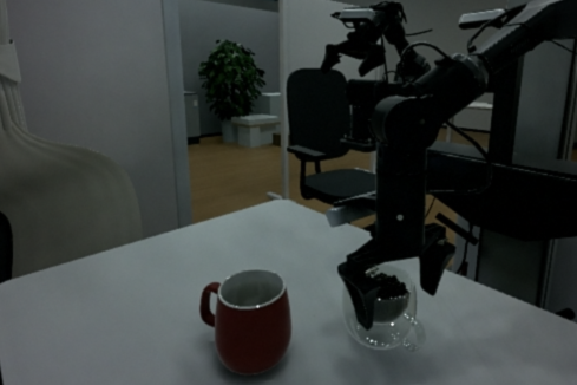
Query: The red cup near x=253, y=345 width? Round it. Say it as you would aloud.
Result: Four inches.
